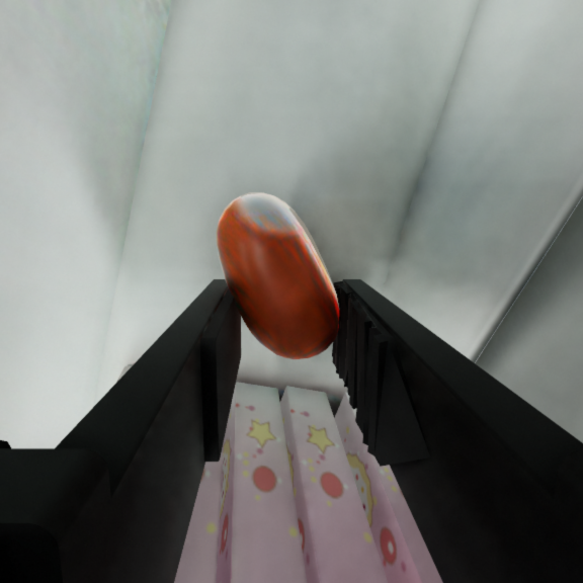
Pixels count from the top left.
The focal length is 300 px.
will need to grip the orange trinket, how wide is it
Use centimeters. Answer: 2.8
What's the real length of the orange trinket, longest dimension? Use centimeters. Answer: 5.2
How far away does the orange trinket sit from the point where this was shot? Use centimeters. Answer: 7.6
